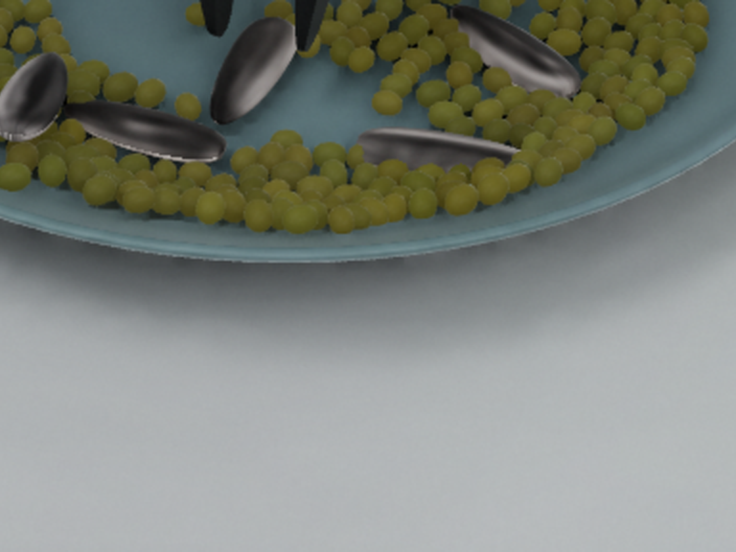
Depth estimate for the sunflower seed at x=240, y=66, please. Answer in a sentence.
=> Relative to the camera, the sunflower seed at x=240, y=66 sits at a depth of 55.4 cm.
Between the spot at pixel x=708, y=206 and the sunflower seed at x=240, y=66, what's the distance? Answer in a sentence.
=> The spot at pixel x=708, y=206 and the sunflower seed at x=240, y=66 sit about 7.6 cm from each other.
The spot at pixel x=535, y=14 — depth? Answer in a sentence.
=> Seen from the camera, the spot at pixel x=535, y=14 lies at a depth of 57.6 cm.
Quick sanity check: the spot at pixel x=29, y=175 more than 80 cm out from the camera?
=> no
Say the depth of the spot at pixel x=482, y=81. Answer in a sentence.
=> The camera depth at the spot at pixel x=482, y=81 is 56.1 cm.
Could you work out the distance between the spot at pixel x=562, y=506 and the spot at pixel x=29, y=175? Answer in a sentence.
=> Between the spot at pixel x=562, y=506 and the spot at pixel x=29, y=175, the distance is 9.4 cm.
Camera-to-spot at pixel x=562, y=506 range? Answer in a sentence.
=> In this image, the depth of the spot at pixel x=562, y=506 is roughly 49.3 cm.
